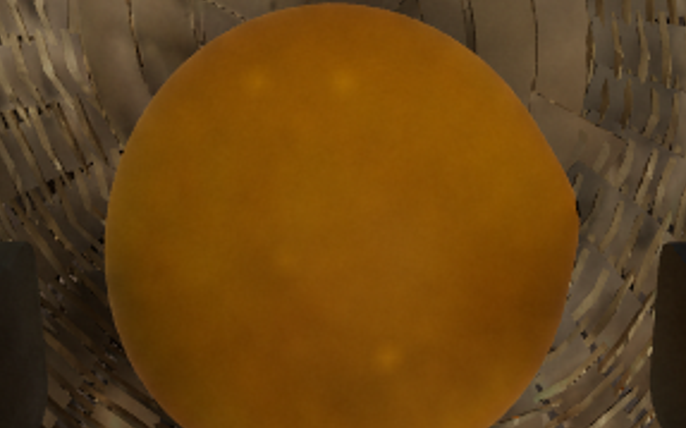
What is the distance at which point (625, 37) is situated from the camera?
0.164 m

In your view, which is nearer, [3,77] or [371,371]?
[371,371]

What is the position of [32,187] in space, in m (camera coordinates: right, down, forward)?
(-0.044, -0.004, 0.168)

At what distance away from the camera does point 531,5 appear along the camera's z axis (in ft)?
0.531

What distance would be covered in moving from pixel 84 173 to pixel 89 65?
0.015 m

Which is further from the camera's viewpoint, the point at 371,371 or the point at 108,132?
the point at 108,132

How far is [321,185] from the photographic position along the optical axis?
4.70 inches

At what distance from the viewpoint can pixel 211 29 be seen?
164 mm

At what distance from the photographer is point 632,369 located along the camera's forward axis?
0.169 m

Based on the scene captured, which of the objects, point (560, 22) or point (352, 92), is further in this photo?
point (560, 22)

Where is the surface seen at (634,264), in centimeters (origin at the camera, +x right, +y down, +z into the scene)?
(4.2, 0.7, 17.1)

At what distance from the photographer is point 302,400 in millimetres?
124

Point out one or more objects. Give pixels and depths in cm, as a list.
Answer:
- fruit (268, 211): 12.0 cm

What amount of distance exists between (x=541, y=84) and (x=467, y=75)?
3.6cm

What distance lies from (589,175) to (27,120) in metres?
0.079

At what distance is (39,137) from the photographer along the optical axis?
0.166m

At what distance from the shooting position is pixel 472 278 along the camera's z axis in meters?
0.123

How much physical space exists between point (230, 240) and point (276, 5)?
52mm
